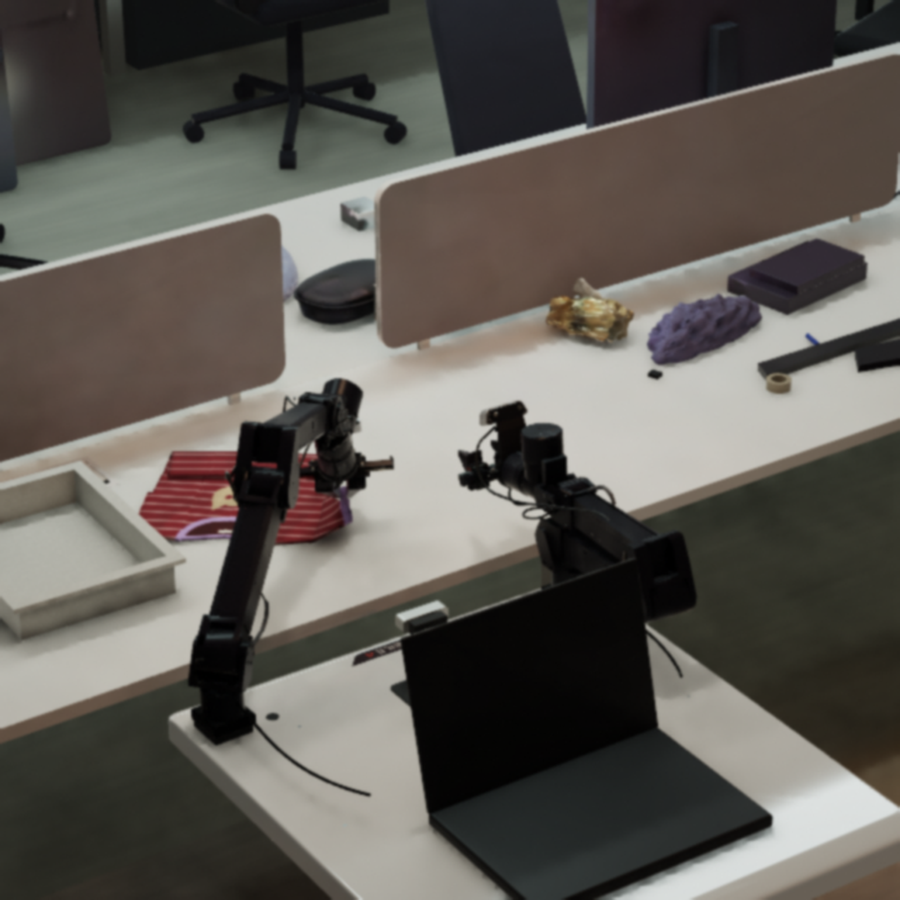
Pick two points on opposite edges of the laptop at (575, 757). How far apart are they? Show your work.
Real span ≈ 41.3 cm
Edge pixels: (510, 600), (628, 885)
Apparent span = √((628 - 510)² + (885 - 600)²) = 308 px
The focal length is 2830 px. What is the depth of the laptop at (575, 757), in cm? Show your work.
Depth = focal length × real span / apparent span = 2830 × 41.3 / 308 = 379.5 cm
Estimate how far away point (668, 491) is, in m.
4.582
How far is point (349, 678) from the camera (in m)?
4.087
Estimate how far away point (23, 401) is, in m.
4.621
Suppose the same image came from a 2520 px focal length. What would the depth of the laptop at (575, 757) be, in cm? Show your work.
Depth = focal length × real span / apparent span = 2520 × 41.3 / 308 = 337.9 cm
